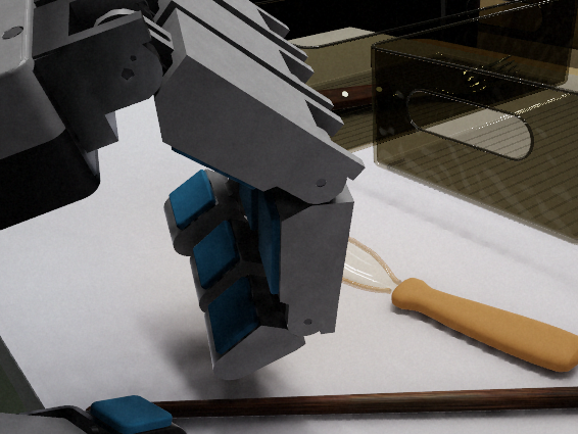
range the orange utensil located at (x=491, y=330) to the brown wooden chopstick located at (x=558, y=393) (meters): 0.040
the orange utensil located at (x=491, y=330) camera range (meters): 0.282
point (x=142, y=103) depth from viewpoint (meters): 0.611
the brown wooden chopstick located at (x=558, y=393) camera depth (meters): 0.248
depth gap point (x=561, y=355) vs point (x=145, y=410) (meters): 0.040
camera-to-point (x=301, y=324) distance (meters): 0.236
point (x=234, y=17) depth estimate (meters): 0.223
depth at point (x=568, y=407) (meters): 0.248
